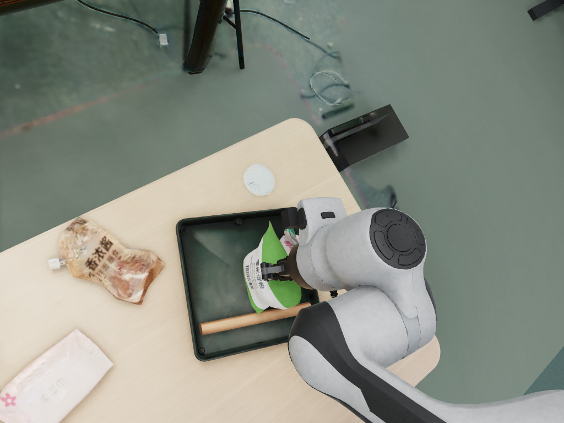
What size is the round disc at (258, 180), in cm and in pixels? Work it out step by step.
Physical size ≈ 7.6 cm
Edge pixels: (247, 168), (270, 192)
Size in the image = √((270 - 247)² + (192 - 168)²) = 33 px
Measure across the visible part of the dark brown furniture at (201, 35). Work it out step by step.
Physical size ≈ 8.3 cm
Edge pixels: (193, 33), (216, 39)
Size in the image = √((216 - 193)² + (39 - 33)²) = 24 px
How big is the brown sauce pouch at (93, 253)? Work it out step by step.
Physical size ≈ 18.8 cm
Edge pixels: (61, 236), (150, 283)
Size in the image = √((150 - 61)² + (283 - 236)²) = 101 px
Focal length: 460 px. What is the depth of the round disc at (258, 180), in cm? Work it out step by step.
Depth = focal length · physical size / size in the image = 460 · 7.6 / 33 = 105.9 cm
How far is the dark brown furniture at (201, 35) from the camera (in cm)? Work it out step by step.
Depth = focal length · physical size / size in the image = 460 · 8.3 / 24 = 159.1 cm
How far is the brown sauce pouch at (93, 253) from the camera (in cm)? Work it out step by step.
Depth = focal length · physical size / size in the image = 460 · 18.8 / 101 = 85.6 cm
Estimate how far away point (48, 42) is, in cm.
168.2
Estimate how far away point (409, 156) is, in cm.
218.8
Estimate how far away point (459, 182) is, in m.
2.27
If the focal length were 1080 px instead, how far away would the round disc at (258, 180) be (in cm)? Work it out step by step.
Depth = focal length · physical size / size in the image = 1080 · 7.6 / 33 = 248.7 cm
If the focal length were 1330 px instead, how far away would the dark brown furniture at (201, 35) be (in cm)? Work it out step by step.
Depth = focal length · physical size / size in the image = 1330 · 8.3 / 24 = 460.0 cm
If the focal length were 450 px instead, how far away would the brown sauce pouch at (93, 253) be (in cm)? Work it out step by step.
Depth = focal length · physical size / size in the image = 450 · 18.8 / 101 = 83.8 cm
